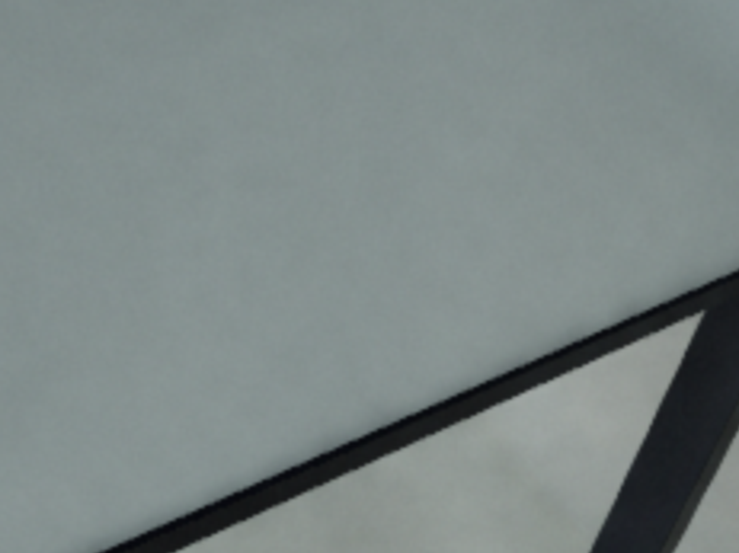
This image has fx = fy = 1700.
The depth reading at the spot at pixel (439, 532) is 61.5 in.
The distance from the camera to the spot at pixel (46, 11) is 16.8 in.
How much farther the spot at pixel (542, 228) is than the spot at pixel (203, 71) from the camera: 7.3 in.
